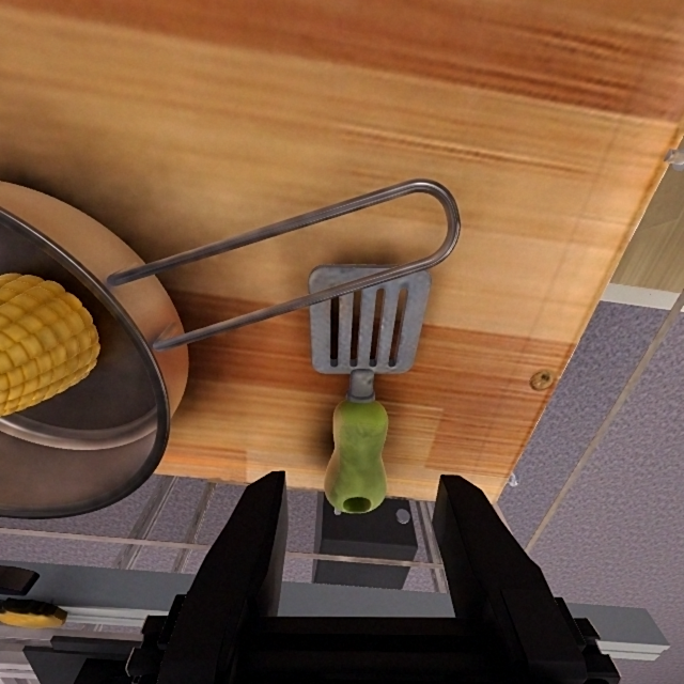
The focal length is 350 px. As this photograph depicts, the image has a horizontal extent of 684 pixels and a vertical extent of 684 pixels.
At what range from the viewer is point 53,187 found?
0.09 metres

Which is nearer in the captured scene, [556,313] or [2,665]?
[556,313]

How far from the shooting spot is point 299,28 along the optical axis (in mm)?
77

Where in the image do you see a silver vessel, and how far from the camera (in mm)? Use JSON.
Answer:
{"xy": [74, 426], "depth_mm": 126}

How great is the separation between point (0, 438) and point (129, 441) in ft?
0.14

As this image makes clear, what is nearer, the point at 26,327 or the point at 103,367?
the point at 26,327

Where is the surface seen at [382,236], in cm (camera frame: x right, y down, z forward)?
(1.1, -2.9, 9.7)

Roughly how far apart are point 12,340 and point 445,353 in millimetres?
116

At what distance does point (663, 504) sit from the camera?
1.04m

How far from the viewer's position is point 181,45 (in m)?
0.08

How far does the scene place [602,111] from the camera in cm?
8.4

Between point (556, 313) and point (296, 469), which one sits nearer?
point (556, 313)

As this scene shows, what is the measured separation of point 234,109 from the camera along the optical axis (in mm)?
84

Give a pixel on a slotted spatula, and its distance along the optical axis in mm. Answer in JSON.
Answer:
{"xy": [360, 432], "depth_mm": 104}

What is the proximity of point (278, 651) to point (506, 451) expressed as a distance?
0.329ft

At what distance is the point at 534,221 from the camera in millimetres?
96

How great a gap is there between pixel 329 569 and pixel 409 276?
649mm

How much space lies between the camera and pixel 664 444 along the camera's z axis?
93.2 cm

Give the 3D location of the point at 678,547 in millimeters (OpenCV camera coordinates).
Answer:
(1091, 668, 1140)
